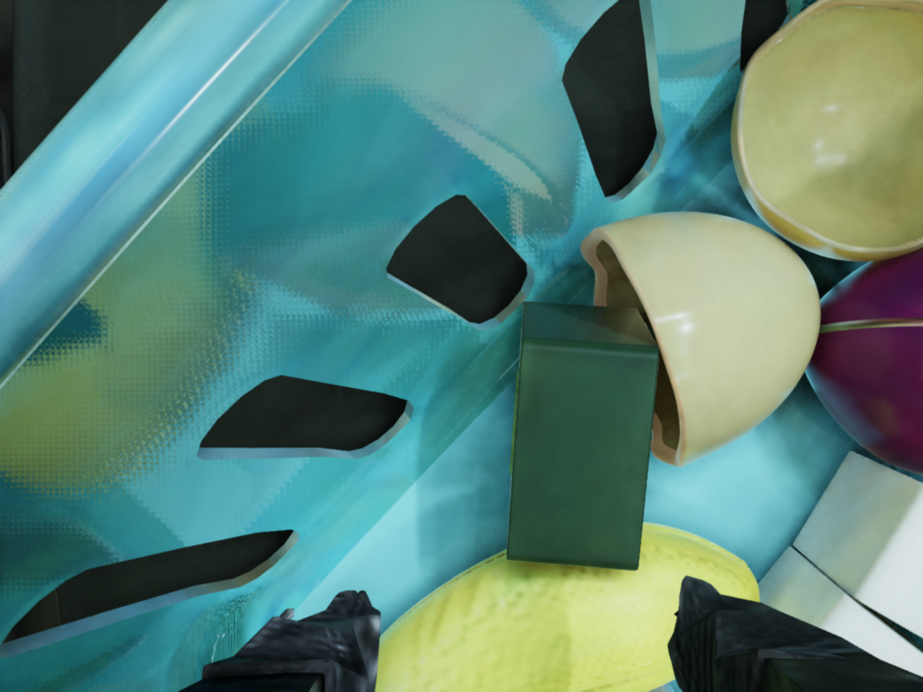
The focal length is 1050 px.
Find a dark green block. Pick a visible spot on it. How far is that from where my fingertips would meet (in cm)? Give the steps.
Where the fingertips would meet: at (523, 608), depth ≈ 13.8 cm
Dark green block: at (585, 473), depth ≈ 16.3 cm
Ahead = object depth - fingertip depth = 16.3 - 13.8 = 2.5 cm
Right of the fingertips ≈ 1.1 cm
Down from the fingertips ≈ -1.5 cm
Straight-line distance = √(ahead² + right² + down²) = √(2.5² + 1.1² + (-1.5)²) = 3.1 cm
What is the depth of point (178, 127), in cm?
7.3
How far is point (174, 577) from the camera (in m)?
0.211
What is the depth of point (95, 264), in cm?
7.6
